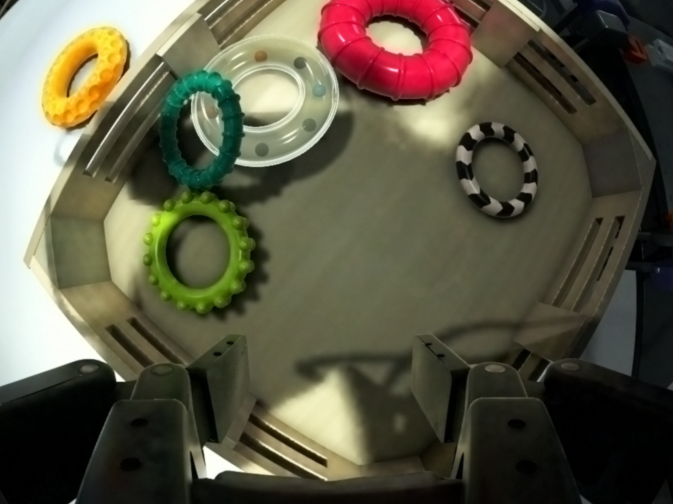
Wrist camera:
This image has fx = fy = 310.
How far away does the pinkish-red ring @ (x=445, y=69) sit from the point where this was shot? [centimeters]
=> It's 14.1 cm away.
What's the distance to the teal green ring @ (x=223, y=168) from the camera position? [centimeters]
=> Somewhere near 13.7 cm.
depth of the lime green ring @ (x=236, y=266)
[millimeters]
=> Looks like 152 mm.
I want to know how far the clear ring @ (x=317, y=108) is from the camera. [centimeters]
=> Approximately 14.2 cm.
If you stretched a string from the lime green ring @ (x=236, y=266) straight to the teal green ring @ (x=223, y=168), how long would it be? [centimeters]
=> Approximately 5.0 cm.
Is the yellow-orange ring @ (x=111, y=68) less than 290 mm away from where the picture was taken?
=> Yes
